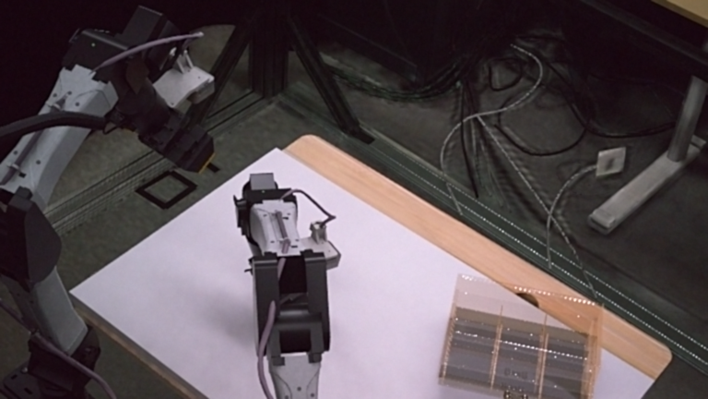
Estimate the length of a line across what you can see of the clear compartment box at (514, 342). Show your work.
Real size ≈ 23.0 cm
Edge pixels: (446, 328), (600, 360)
Size in the image = √((600 - 446)² + (360 - 328)²) = 157 px
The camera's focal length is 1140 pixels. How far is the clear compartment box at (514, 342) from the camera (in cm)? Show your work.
Depth = focal length · real size / size in the image = 1140 · 23.0 / 157 = 167.0 cm
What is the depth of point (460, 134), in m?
3.219
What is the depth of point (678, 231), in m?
2.976
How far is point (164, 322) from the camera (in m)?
1.791
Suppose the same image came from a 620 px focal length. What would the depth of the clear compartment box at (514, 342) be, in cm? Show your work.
Depth = focal length · real size / size in the image = 620 · 23.0 / 157 = 90.8 cm
